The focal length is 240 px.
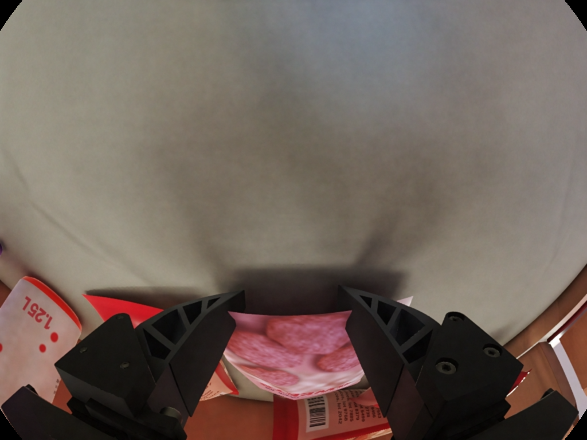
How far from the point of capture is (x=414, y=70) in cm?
6.3

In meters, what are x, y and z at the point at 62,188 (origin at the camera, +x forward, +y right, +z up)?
(0.084, -0.120, 0.017)

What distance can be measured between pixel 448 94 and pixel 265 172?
2.93 inches

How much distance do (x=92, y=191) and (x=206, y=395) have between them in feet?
0.600

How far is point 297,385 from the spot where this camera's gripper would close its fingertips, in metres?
0.078

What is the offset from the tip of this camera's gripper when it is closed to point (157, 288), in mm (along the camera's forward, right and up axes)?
(4, -79, 0)

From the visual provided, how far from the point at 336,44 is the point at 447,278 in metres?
0.136

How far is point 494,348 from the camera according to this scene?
0.040 meters

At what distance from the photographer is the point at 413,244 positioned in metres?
0.106

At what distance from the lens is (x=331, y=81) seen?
0.067 m

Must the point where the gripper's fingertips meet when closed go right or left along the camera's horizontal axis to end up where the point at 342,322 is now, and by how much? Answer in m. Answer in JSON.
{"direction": "right", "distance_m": 0.025}

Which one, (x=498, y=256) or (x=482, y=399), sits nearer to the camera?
(x=482, y=399)

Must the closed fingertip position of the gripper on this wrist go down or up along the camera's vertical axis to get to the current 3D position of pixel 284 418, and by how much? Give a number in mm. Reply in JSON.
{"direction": "down", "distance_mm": 181}

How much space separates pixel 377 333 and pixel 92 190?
0.135m

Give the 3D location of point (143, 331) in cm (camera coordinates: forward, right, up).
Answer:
(6.5, -5.1, -3.8)

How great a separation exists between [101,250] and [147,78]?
0.328 ft

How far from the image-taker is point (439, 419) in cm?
3.0

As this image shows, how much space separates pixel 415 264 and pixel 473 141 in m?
0.068

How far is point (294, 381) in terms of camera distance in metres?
0.136

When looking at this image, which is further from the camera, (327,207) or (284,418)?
(284,418)

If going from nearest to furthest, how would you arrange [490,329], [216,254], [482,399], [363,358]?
1. [482,399]
2. [363,358]
3. [216,254]
4. [490,329]

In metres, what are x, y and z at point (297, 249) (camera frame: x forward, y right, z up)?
(0.106, 0.002, -0.013)

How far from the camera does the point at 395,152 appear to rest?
8.1cm

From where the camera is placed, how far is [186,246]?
10.5cm

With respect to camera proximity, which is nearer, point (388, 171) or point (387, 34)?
point (387, 34)

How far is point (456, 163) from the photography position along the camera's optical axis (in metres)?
0.082

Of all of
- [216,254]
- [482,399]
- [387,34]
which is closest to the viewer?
[482,399]
